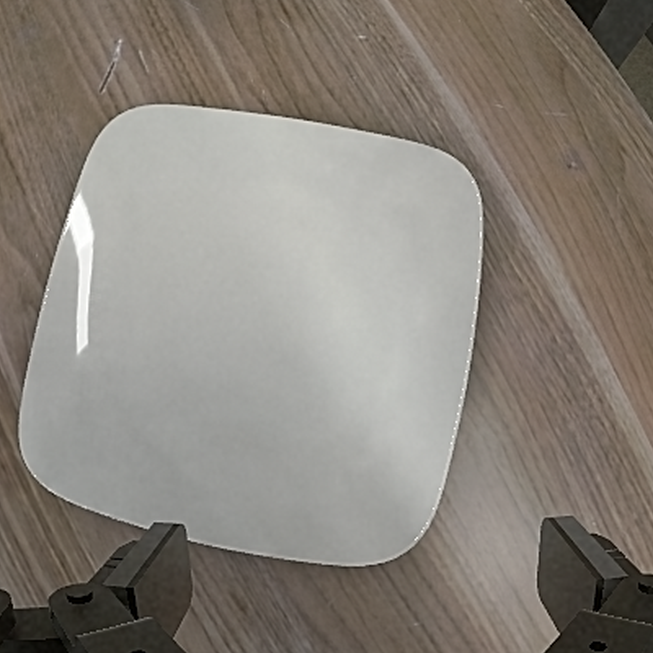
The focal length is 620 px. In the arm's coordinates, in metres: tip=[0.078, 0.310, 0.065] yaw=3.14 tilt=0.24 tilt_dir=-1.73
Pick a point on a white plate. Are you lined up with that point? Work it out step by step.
White plate: at (237, 377)
Where the gripper would land: (351, 499)
Offset right in the image ~ -0.053 m
Offset up in the image ~ 0.057 m
Image right, in the arm's axes = (cos(yaw), sin(yaw)) = (cos(3.14), sin(3.14)) = (-1.000, 0.002)
Image up, in the arm's axes = (-sin(yaw), cos(yaw)) = (-0.002, -1.000)
Move = offset right * image right + offset up * image up = -0.053 * (-1.000, 0.002) + 0.057 * (-0.002, -1.000) = (0.053, -0.057) m
Target = tip + move = (0.078, 0.310) + (0.053, -0.057) = (0.131, 0.253) m
Distance to move = sqrt(0.053**2 + (-0.057)**2) = 0.078 m
Lined up (within 0.02 m)? 0.078 >= 0.02, so no
